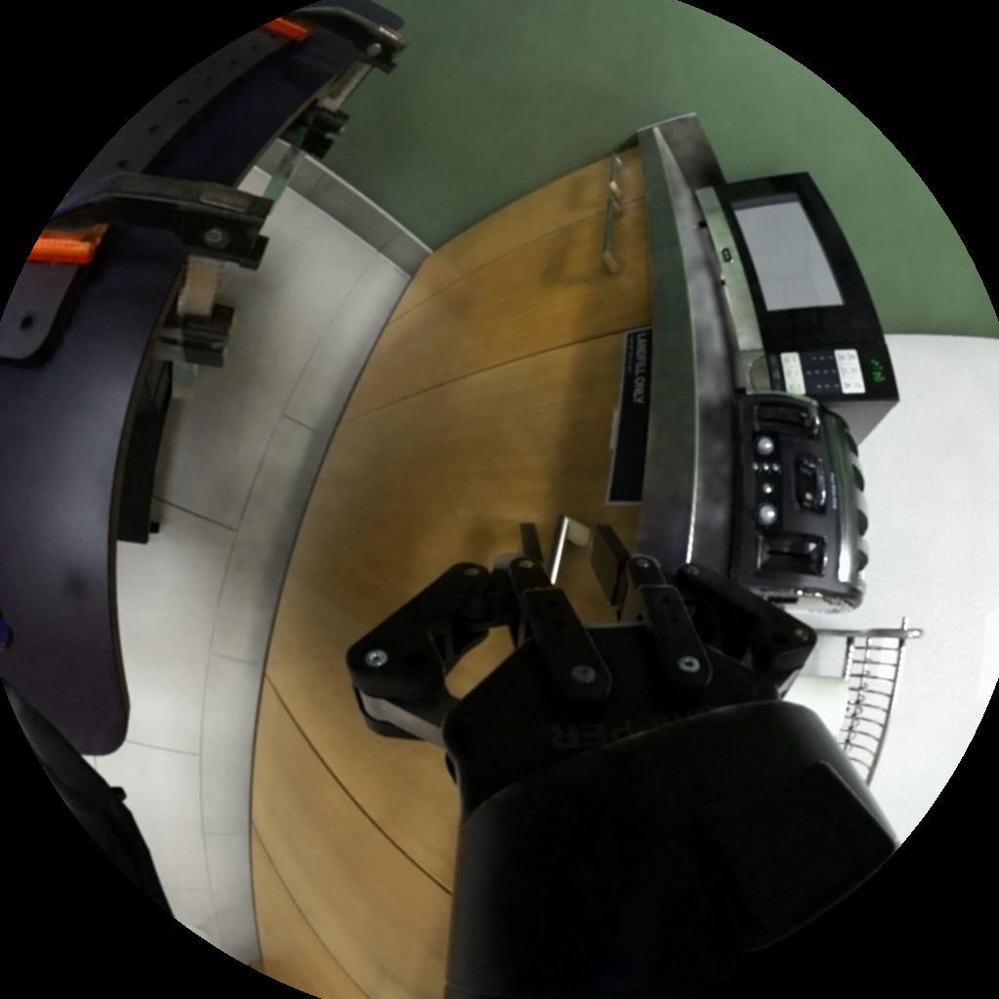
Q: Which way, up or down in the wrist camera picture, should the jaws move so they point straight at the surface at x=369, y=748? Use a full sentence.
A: As shown by the wrist cam, the gripper reaches the surface at x=369, y=748 in aim by moving down.
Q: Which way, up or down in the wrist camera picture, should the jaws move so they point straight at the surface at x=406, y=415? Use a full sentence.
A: As shown by the wrist cam, the gripper reaches the surface at x=406, y=415 in aim by moving up.
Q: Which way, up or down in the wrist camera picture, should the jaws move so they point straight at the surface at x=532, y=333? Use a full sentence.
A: As shown by the wrist cam, the gripper reaches the surface at x=532, y=333 in aim by moving up.
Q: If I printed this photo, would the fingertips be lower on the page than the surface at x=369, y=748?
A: No.
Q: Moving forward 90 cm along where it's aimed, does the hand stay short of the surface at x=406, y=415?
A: no
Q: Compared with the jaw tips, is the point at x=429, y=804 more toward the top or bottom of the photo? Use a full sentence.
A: The point at x=429, y=804 is nearer the bottom of the photo than the jaw tips.
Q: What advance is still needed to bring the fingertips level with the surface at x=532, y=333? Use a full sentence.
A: In the pointing direction, the distance still to close between the jaws and the surface at x=532, y=333 is 31.2 cm.
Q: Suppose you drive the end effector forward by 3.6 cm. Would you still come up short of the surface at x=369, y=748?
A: yes
